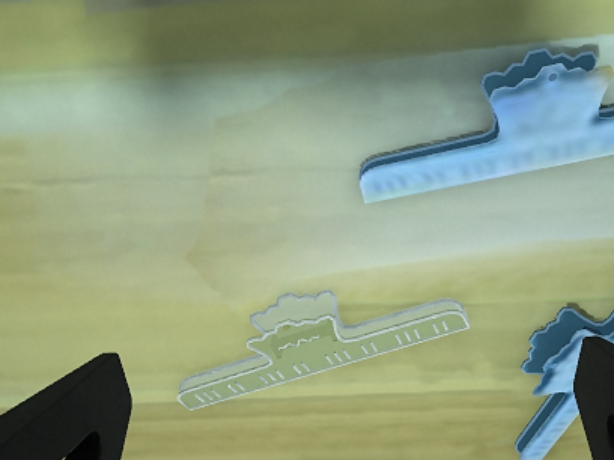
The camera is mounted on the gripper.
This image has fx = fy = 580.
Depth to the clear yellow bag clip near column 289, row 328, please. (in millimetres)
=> approx. 249 mm
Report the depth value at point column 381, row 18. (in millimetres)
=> approx. 204 mm
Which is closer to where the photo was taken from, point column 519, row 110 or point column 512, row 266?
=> point column 519, row 110
